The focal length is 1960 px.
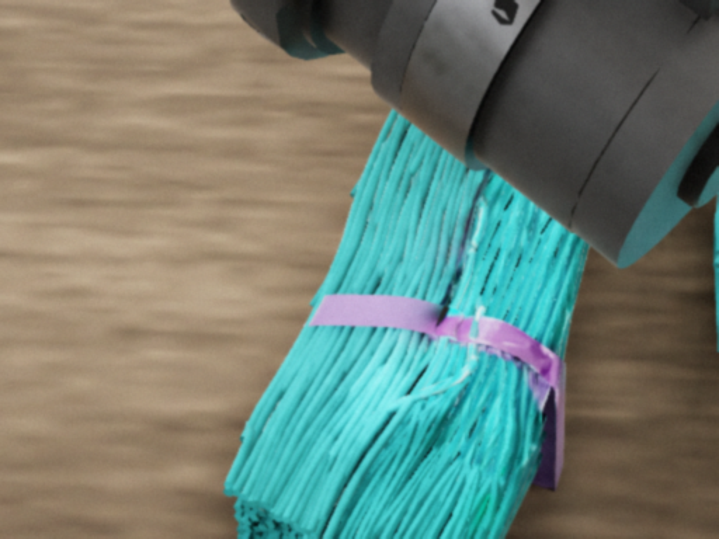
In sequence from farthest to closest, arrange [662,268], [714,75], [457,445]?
1. [662,268]
2. [457,445]
3. [714,75]

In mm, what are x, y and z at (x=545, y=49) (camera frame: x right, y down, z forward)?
(27, -32, 282)

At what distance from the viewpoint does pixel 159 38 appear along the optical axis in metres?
0.723

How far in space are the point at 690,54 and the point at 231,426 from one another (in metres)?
0.312

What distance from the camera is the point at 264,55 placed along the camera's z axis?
0.711 metres

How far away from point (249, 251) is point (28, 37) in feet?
0.515

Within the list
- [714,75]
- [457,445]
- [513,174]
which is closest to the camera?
[714,75]

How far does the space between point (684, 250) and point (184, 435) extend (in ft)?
0.558

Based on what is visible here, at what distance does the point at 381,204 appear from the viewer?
574 mm

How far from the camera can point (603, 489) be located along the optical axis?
21.26 inches

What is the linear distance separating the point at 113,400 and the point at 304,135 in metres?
0.139

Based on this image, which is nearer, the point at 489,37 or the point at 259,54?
the point at 489,37

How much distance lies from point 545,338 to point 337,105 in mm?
182

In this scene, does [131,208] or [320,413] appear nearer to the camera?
[320,413]

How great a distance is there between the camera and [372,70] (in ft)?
0.997

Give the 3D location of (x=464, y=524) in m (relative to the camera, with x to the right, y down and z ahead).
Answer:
(0.026, 0.064, 0.492)

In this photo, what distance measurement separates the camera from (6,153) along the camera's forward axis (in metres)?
0.672

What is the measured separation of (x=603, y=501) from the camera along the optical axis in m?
0.536

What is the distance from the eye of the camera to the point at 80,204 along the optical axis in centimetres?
64.9

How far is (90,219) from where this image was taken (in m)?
0.642

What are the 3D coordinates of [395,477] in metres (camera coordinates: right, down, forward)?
(0.009, 0.054, 0.504)

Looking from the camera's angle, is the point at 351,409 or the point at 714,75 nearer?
the point at 714,75

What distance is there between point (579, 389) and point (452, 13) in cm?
29.9
